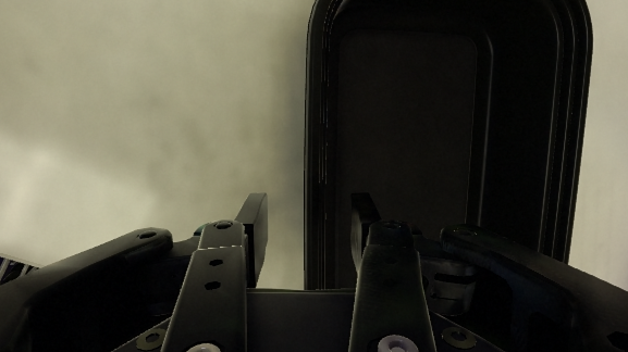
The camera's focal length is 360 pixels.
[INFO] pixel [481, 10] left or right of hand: Right.
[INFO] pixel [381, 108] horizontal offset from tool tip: Right 4.1 centimetres.
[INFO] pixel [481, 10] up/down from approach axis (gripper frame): Up 9.8 centimetres.
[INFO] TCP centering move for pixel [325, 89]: Right 0.7 centimetres, then up 5.2 centimetres.
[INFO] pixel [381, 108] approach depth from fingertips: 6.5 centimetres.
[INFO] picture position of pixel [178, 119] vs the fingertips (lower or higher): Higher.
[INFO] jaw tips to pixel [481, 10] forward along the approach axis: 7.3 centimetres.
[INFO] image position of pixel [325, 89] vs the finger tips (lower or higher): Higher.
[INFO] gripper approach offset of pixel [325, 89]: 1.6 centimetres.
